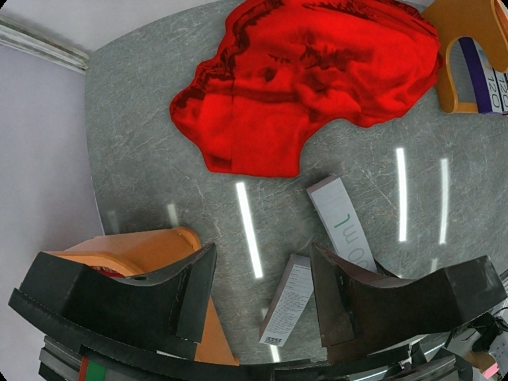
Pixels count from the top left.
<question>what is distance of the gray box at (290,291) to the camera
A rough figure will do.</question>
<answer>28 cm</answer>
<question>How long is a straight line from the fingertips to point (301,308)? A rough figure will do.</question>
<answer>22 cm</answer>
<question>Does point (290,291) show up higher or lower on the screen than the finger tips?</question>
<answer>lower</answer>
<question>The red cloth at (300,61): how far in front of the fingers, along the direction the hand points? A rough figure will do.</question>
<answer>17 cm</answer>
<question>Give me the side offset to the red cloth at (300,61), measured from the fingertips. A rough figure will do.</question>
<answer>4 cm to the right</answer>
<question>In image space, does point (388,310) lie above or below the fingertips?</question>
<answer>below</answer>
